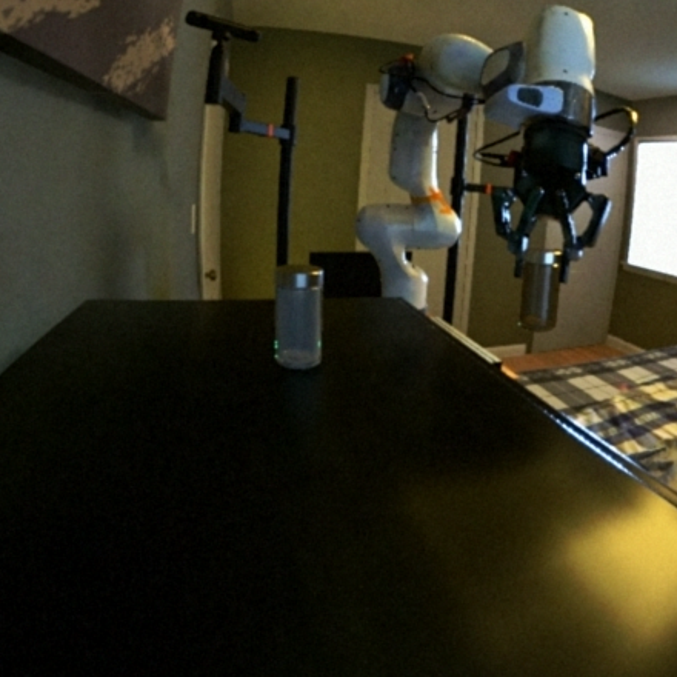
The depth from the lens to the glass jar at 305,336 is forty centimetres.
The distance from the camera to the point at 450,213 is ninety-nine centimetres.
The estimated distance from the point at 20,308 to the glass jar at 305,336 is thirty-one centimetres.
